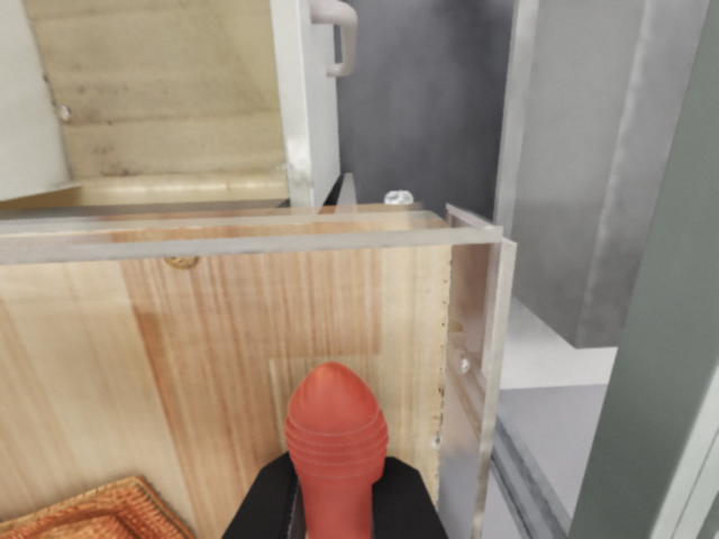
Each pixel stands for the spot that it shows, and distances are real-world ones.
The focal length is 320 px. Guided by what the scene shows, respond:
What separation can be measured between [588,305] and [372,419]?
31.1cm

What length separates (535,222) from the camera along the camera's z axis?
1.196 ft

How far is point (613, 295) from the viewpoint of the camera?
29.0 cm

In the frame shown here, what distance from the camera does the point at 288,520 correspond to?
0.213ft

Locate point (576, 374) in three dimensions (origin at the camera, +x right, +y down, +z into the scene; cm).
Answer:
(34.3, 16.6, 50.5)

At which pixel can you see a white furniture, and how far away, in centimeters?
[296, 26], 12.3 centimeters

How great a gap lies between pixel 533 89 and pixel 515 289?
0.770 feet

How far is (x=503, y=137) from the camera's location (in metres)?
0.39

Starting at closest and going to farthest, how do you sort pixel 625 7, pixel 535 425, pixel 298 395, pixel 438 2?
1. pixel 298 395
2. pixel 625 7
3. pixel 438 2
4. pixel 535 425

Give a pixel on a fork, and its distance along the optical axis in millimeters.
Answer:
(354, 425), 57 millimeters

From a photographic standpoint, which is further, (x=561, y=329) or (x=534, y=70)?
(x=534, y=70)

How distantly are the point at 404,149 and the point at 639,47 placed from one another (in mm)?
348

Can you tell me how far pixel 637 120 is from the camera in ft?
0.79

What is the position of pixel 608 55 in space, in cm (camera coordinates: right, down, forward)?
(19.6, -16.9, 25.2)

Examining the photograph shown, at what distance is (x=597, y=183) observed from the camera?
270 millimetres

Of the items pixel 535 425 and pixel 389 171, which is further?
pixel 535 425

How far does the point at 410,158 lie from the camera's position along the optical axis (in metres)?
0.55

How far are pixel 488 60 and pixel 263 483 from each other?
2.038 feet

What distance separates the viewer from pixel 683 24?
0.22 m
